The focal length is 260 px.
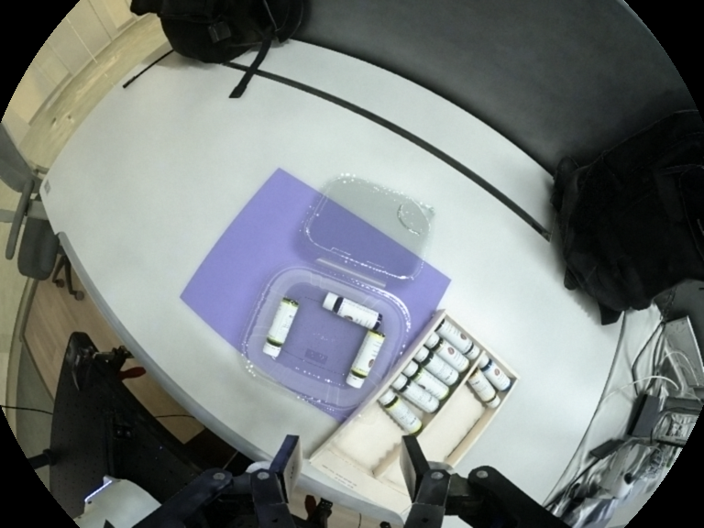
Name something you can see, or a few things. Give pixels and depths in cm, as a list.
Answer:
- white bottle (481, 387): 31.6 cm
- black backpack (606, 217): 30.4 cm

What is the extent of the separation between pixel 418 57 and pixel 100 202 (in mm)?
743

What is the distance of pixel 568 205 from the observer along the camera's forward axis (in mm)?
369

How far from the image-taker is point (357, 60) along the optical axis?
0.476 metres

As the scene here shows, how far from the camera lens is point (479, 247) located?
1.278ft

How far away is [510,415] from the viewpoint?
33.0 centimetres

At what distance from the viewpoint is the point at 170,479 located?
239 mm

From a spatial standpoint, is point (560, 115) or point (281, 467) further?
point (560, 115)

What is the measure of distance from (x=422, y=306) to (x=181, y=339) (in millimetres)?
364

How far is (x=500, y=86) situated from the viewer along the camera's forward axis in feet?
1.205

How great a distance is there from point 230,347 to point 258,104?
445mm

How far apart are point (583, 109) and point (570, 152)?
111 mm

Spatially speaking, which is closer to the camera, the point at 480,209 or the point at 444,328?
the point at 444,328

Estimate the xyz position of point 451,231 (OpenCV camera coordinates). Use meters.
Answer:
(0.158, -0.052, 0.391)

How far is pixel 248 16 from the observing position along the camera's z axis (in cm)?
36.3

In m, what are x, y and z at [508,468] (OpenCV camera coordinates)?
(0.281, 0.368, 0.306)

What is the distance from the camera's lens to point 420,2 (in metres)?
0.290

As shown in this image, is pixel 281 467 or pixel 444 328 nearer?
pixel 281 467
